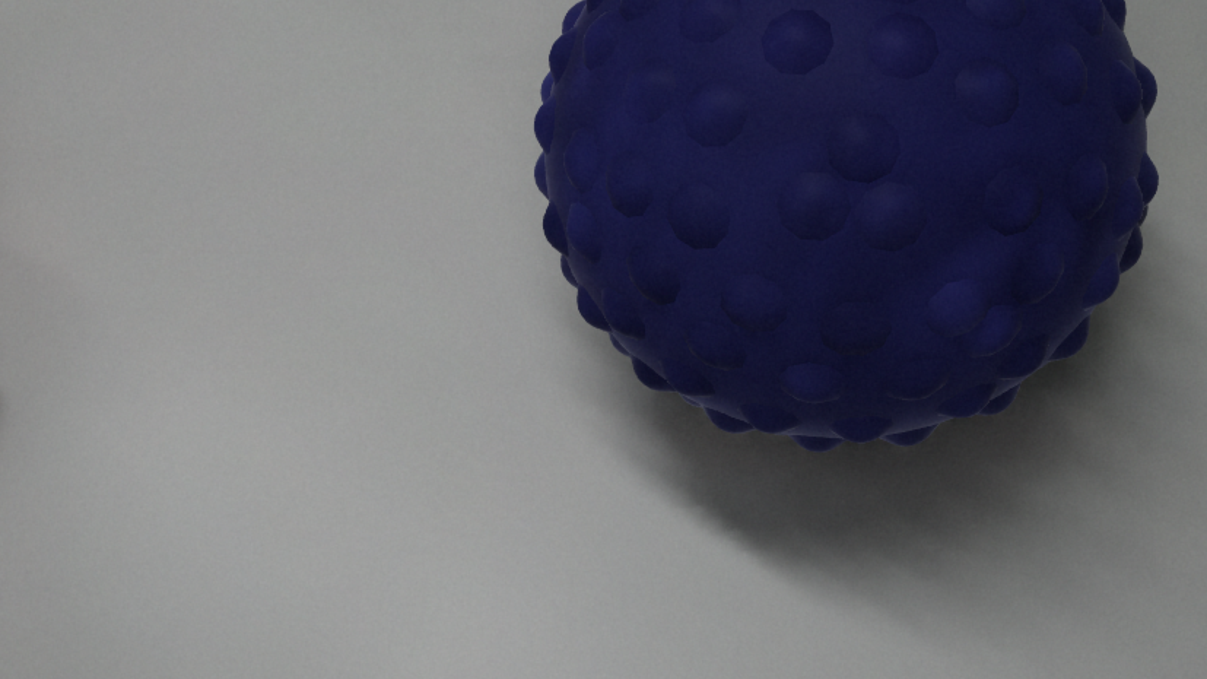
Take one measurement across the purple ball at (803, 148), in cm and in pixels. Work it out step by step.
Physical size ≈ 7.9 cm
Edge pixels: (542, 148), (1146, 148)
Size in the image = 1146 - 542 = 604 px
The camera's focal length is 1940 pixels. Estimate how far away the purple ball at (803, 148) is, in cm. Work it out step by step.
Distance = focal length × physical size / size in the image = 1940 × 7.9 / 604 = 25.4 cm
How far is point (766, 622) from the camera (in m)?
0.293
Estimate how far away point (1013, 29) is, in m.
0.240
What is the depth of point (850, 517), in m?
0.298
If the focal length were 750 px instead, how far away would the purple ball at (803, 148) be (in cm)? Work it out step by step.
Distance = focal length × physical size / size in the image = 750 × 7.9 / 604 = 9.8 cm
